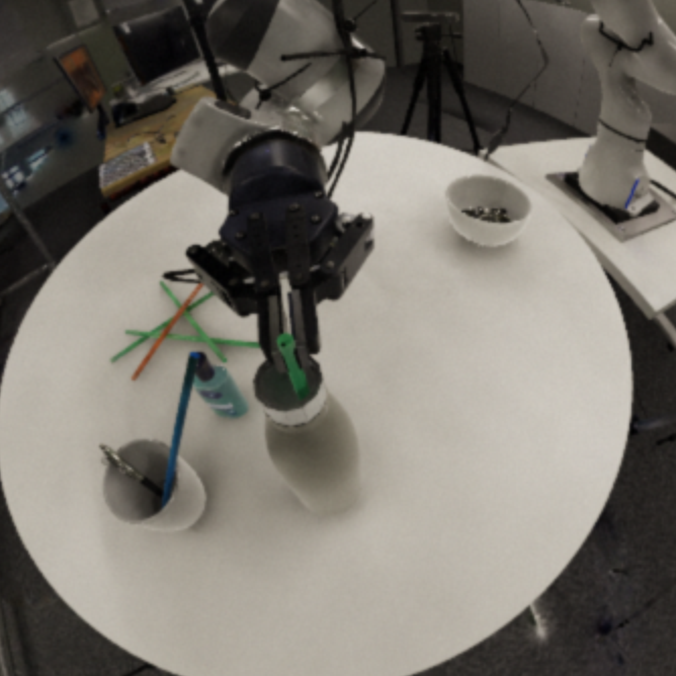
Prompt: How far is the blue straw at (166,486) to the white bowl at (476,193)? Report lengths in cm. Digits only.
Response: 67.0

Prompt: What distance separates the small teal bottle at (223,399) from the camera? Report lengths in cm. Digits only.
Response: 41.1

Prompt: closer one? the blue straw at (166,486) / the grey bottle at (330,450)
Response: grey bottle

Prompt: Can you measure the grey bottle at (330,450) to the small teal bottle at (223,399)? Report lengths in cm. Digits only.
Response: 22.2

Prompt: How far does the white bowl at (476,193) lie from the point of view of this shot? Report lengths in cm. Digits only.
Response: 62.5

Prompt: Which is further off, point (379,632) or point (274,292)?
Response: point (379,632)

